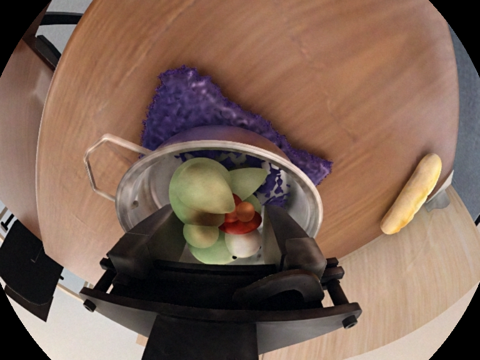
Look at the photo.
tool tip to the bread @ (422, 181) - 17.2 centimeters.
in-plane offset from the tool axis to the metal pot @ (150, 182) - 4.4 centimeters left; 2.1 centimeters up.
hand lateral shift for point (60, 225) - 24.1 centimeters left.
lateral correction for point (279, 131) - 3.2 centimeters right.
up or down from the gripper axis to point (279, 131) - Up.
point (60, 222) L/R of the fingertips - Left.
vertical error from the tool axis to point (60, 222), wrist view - 4.8 centimeters down.
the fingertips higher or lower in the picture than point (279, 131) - Lower.
